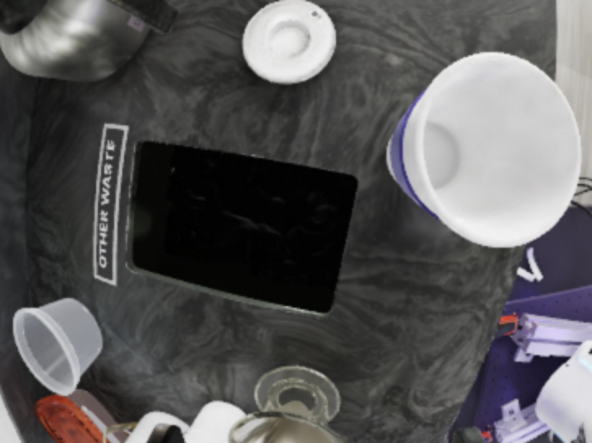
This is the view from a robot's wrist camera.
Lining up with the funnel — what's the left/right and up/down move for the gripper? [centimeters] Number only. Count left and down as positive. (3, 19)
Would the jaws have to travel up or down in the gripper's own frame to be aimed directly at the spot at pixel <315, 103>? up
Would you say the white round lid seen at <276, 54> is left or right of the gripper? left
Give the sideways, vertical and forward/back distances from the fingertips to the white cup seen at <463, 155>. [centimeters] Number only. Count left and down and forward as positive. (-12, -10, 18)
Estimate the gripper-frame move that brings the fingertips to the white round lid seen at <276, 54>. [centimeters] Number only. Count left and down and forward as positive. (4, -19, 20)
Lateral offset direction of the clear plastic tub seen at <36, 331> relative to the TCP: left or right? left
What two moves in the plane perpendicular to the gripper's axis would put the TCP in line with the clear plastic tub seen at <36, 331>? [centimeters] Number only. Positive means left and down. (38, 11)
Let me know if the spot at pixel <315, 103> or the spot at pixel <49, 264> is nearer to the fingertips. spot at pixel <315, 103>
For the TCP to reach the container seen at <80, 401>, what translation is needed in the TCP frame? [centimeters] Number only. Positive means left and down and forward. (34, 22, 19)
